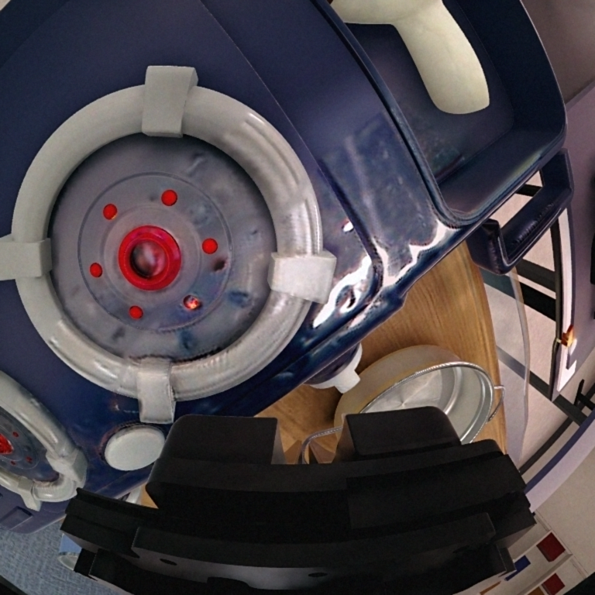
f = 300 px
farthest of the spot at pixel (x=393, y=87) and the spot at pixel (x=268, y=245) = the spot at pixel (x=393, y=87)
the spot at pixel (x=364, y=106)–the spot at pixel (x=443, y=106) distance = 5 centimeters
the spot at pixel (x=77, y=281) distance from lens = 6 centimeters
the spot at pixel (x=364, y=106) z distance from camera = 7 centimeters
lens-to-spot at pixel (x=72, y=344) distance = 6 centimeters
